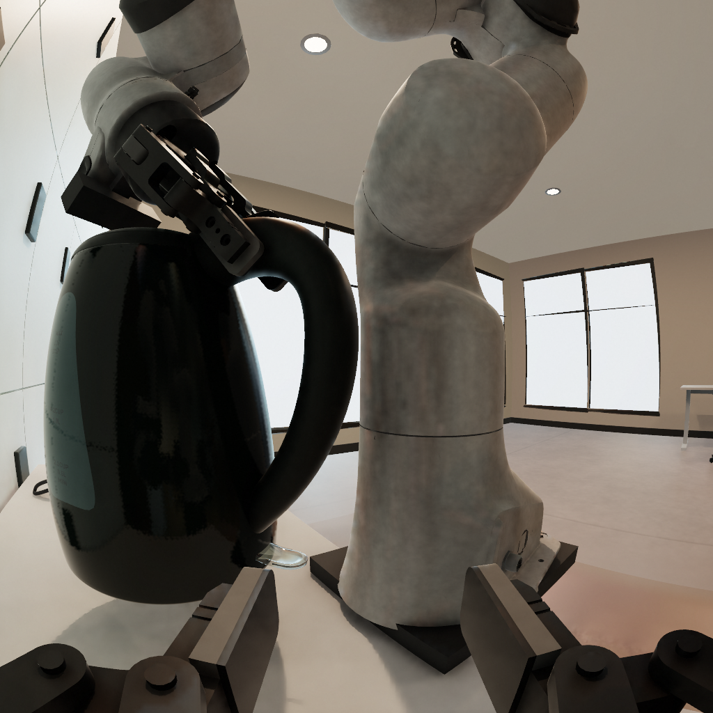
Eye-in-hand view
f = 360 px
Should you shift left or right to be lined up with the black electric kettle at (154,388)? Answer: left
how far is the black electric kettle at (154,388) in front of gripper along the direction its pointing
Measure in inches. Number only. Answer: 3.0
Tell me whether the jaws would still fall short of point (140,443) once pushed 6in along their axis. Write 1 for yes and 0 for no. Answer: 0
If the hand keeps moving straight where it points, how far until the fingertips are level with point (178,347) in inches? Number only. Answer: 3.4
To center point (140,443) on the gripper's axis, what sideways and vertical motion is required in inches? Number only. Count right and down as positive. Answer: (-4.0, -0.9)
How far is point (119,627) from the end of the gripper fingers in inches? Number only. Answer: 9.6
